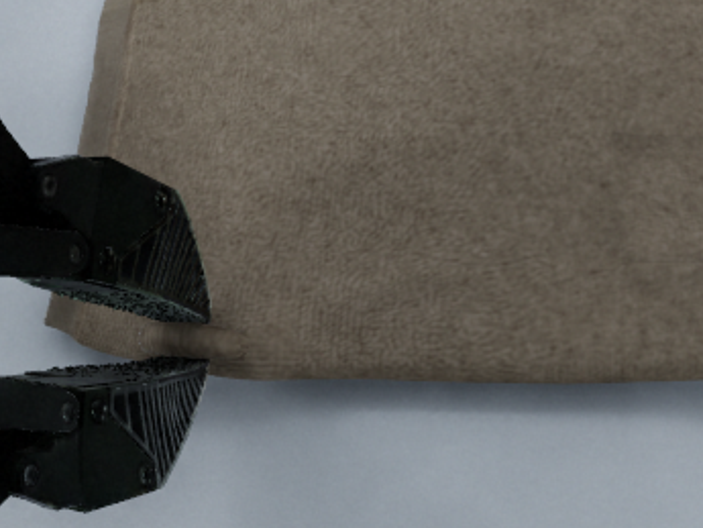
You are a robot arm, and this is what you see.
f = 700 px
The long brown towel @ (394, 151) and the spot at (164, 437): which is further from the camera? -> The long brown towel @ (394, 151)
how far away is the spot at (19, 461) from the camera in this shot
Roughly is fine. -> Approximately 11cm
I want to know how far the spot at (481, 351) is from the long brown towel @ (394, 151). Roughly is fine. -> Approximately 7cm
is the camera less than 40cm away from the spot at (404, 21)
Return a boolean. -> True
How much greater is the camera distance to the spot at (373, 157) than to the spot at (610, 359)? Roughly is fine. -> Approximately 3cm
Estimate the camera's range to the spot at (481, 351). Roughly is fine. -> Approximately 20cm
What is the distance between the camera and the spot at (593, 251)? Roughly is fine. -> Approximately 20cm
